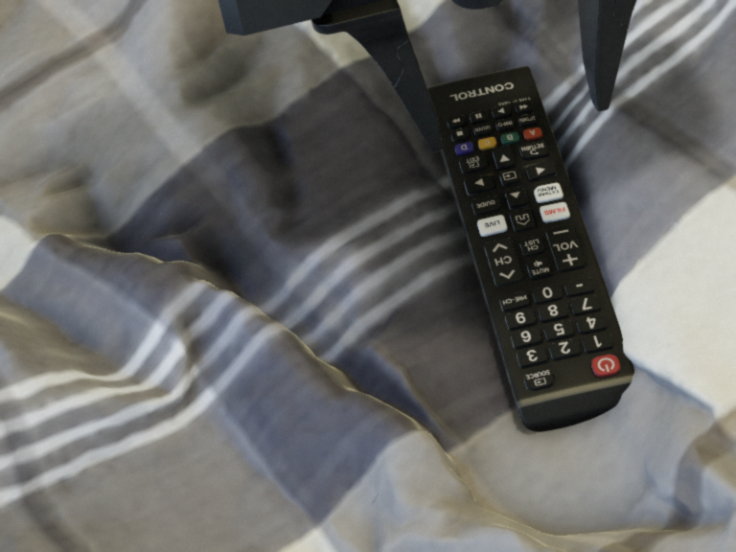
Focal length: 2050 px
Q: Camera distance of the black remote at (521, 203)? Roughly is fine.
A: Looks like 76 cm.
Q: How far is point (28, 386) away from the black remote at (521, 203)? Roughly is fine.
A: Around 20 cm, point to point.
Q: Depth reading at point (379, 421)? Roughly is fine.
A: It's about 69 cm away.
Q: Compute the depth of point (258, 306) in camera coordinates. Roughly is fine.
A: Approximately 75 cm.
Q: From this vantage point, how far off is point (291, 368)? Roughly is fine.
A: Looks like 70 cm.
